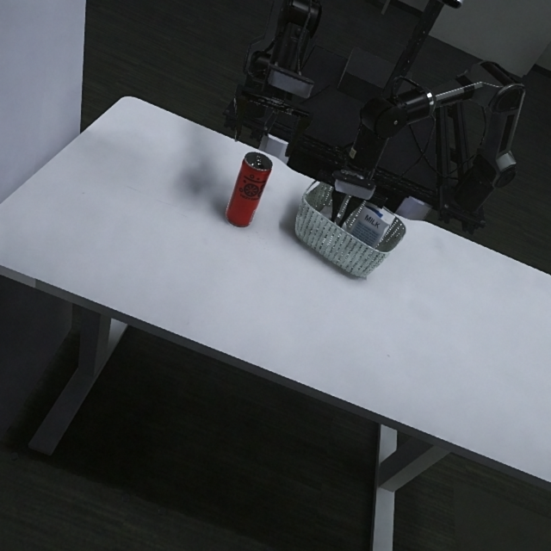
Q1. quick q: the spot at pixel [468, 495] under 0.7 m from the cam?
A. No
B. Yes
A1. A

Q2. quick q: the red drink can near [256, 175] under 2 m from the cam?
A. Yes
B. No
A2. A

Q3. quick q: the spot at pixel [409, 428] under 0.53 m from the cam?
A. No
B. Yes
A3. A

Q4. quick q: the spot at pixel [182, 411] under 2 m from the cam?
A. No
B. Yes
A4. B

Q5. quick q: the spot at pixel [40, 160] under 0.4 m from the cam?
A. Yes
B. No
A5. B

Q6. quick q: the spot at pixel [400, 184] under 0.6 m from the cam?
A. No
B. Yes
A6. A

